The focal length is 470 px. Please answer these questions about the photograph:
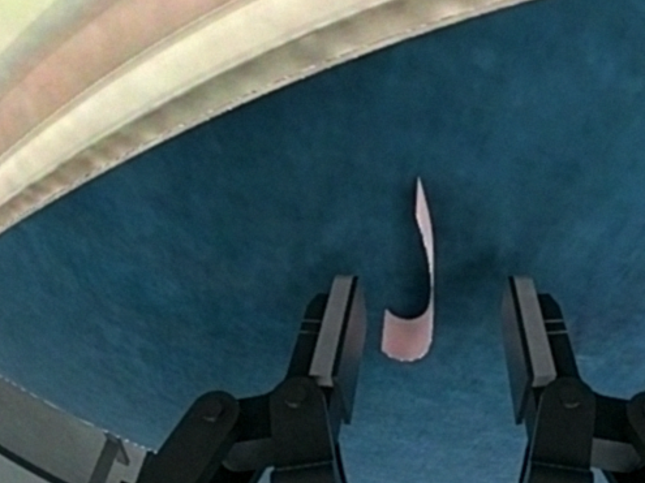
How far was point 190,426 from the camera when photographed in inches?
3.79

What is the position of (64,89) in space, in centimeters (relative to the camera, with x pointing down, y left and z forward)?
(-2.1, 4.0, 6.2)

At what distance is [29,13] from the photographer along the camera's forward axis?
0.169 feet

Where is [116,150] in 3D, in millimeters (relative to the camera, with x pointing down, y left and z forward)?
(-12, 31, 64)

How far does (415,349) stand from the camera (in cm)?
15.1

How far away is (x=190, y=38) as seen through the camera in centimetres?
4.7

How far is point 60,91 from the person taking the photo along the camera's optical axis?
0.203 ft

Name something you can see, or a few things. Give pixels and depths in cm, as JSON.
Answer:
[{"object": "pink strip", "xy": [413, 346], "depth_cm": 15.2}]

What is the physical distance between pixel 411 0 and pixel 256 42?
1.7 cm

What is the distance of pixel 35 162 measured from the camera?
62 millimetres

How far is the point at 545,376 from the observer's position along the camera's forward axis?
9.3 cm

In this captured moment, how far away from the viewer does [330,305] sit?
0.12 metres
